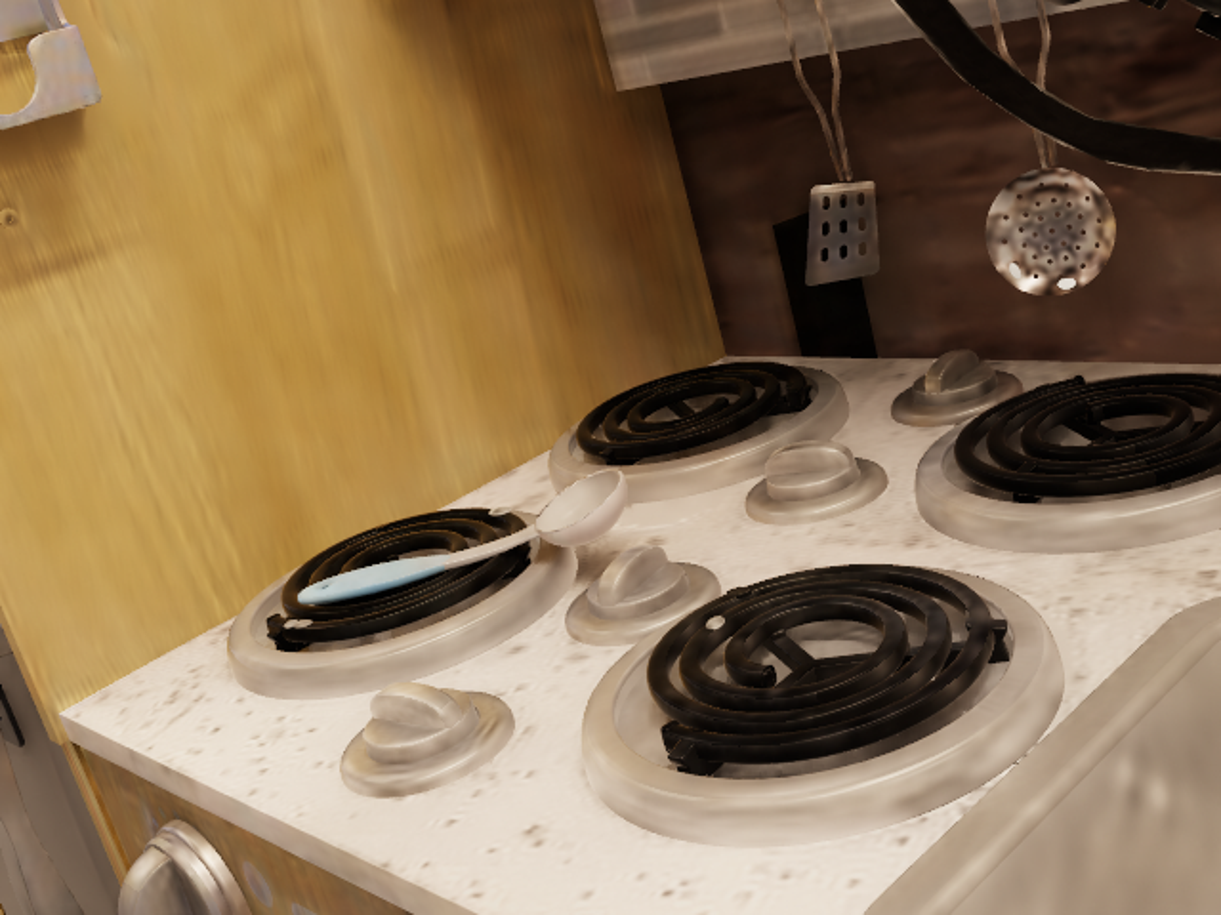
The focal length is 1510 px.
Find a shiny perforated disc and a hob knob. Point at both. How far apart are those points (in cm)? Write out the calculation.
Shiny perforated disc: at (1031, 187), depth: about 56.7 cm
Hob knob: at (836, 473), depth: about 55.9 cm
Offset across the image: about 13.1 cm
Depth offset = 56.7 - 55.9 = 0.8 cm
Distance = sqrt(offset across the image^2 + depth offset^2) = sqrt(13.1^2 + 0.8^2) = 13.1 cm
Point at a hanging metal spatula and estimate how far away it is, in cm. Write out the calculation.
Position in the image: (836, 269)
Edges: (837, 185), (843, 279)
Apparent size = sqrt((843 - 837)^2 + (279 - 185)^2) = 94 px
Physical size: about 4.0 cm
Distance from the camera = focal length * physical size / apparent size = 1510 * 4.0 / 94 = 64.3 cm
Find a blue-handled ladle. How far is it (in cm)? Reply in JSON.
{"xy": [590, 504], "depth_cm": 56.2}
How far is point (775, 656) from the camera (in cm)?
44.5
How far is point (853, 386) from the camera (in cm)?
69.1
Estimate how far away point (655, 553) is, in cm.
51.6
